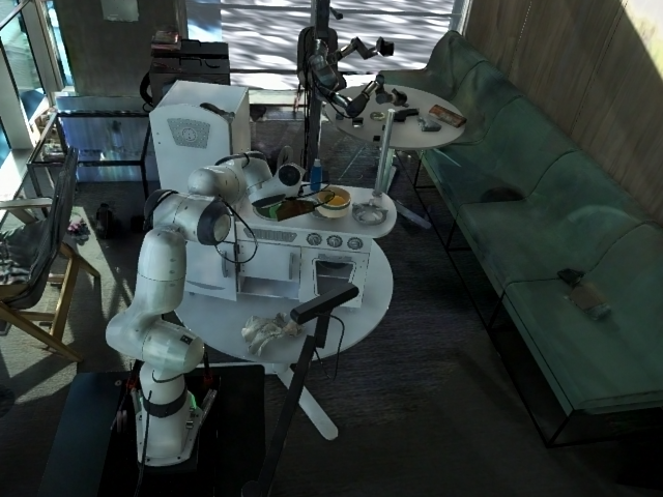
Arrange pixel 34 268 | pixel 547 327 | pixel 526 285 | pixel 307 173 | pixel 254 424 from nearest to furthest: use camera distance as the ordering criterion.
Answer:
pixel 254 424 → pixel 34 268 → pixel 547 327 → pixel 526 285 → pixel 307 173

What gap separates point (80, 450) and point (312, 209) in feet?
3.28

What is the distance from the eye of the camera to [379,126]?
3.45 metres

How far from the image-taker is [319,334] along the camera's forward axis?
1.23 meters

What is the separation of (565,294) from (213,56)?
251.2 centimetres

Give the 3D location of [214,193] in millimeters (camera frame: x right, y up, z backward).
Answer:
(-290, 138, -1270)

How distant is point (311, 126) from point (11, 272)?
200.8 centimetres

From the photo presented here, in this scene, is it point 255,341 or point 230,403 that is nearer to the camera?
point 230,403

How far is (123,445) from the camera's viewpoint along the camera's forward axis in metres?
1.46

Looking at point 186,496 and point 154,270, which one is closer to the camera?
point 154,270

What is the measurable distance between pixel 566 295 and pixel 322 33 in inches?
81.90

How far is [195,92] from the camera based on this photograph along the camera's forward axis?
1.75 m

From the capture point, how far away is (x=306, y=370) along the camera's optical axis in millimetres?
1151

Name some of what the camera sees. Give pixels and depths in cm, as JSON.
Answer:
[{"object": "crumpled beige-grey towel", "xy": [264, 329], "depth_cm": 192.8}, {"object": "lounge chair", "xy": [21, 266], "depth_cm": 267.7}]

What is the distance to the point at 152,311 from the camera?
1.20m

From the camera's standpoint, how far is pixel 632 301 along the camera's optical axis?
2636mm

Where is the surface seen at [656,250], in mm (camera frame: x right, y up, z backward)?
(1650, -8, -2594)

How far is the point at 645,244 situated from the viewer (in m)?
2.65
